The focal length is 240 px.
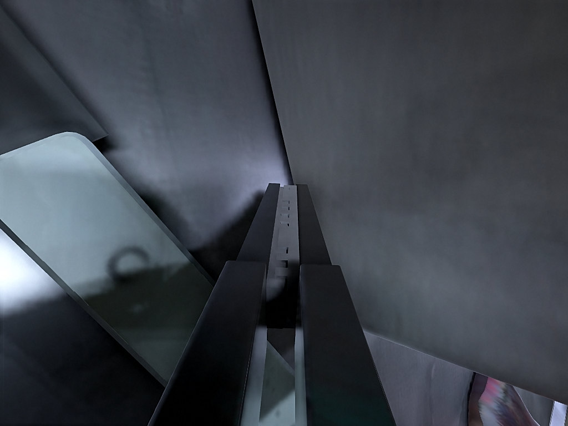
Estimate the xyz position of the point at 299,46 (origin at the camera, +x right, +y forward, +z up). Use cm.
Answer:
(0.5, 7.7, 5.2)

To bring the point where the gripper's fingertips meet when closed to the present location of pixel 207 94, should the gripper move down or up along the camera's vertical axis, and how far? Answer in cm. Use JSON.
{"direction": "up", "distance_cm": 3.7}

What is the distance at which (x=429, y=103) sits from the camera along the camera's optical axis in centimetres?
5.1

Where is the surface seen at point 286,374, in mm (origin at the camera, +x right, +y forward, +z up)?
(1, 69, -46)

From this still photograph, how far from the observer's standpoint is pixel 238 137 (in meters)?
0.089

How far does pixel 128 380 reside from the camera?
0.204ft

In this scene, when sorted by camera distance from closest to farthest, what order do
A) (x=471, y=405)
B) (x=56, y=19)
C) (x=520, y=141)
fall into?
(x=520, y=141)
(x=56, y=19)
(x=471, y=405)

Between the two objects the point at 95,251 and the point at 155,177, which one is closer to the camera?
the point at 95,251

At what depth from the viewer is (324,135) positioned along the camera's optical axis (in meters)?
0.076

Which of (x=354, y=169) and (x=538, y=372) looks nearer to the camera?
(x=538, y=372)

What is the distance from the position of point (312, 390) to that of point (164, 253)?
0.148 feet

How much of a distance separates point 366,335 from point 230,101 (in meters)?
0.119

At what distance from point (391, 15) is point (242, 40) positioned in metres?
0.062

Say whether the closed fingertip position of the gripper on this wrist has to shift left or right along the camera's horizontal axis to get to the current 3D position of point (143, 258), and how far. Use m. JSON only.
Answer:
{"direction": "left", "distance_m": 0.031}

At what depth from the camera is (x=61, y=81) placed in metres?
0.053

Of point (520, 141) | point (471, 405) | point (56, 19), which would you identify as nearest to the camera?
point (520, 141)

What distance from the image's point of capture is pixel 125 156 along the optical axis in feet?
0.221

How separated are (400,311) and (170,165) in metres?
0.079

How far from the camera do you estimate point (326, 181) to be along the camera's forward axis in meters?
0.079

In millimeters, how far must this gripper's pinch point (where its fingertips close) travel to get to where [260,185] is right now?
17

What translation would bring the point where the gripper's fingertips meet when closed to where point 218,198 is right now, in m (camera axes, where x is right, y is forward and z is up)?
(-0.023, 0.002, 0.001)

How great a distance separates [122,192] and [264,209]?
31 millimetres

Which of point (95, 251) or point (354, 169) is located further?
point (354, 169)

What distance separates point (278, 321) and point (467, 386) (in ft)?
0.704

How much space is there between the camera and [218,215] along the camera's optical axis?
3.19 inches

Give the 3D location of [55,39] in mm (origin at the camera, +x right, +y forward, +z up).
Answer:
(-58, 61, 44)

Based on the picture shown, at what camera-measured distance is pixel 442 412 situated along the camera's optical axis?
0.150 meters
